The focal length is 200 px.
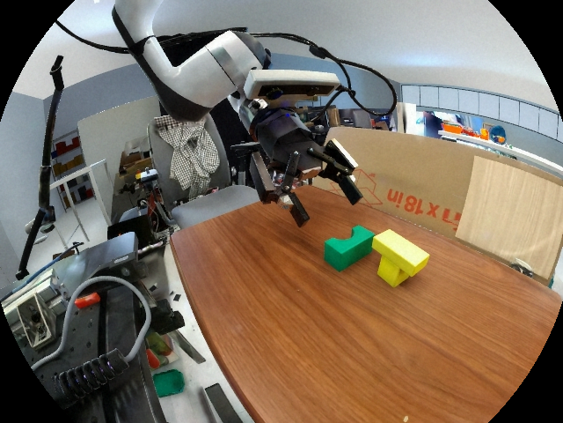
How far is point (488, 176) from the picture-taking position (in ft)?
0.703

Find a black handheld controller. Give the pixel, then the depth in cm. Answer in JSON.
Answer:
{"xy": [105, 359], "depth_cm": 7.7}

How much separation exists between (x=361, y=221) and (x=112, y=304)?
0.371 metres

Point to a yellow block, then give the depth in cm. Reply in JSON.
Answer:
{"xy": [385, 241], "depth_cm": 19.5}

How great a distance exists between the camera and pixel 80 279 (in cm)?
18.0

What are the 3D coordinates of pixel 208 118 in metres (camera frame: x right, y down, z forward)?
(-0.470, -0.601, 1.167)

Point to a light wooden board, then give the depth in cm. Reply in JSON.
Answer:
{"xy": [495, 218], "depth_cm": 20.3}

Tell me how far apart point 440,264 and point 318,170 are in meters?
0.211

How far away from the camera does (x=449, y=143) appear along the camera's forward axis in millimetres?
273

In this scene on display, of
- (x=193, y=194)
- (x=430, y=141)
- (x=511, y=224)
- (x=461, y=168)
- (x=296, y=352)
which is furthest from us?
(x=193, y=194)

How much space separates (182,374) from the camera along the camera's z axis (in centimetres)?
64.1

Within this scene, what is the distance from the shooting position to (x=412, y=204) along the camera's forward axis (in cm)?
33.7

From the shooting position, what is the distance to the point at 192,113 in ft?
0.864

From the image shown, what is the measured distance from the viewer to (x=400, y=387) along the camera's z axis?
9.5cm

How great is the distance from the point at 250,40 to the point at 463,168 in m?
0.407

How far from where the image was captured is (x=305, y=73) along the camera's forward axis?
22.2 cm

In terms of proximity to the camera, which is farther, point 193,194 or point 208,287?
point 193,194

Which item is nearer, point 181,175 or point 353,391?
point 353,391

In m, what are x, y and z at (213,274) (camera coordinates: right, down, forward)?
(-0.086, 0.079, 0.239)

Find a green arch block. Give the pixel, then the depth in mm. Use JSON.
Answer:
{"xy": [361, 246], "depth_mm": 228}

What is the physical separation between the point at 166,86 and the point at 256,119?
0.483 feet
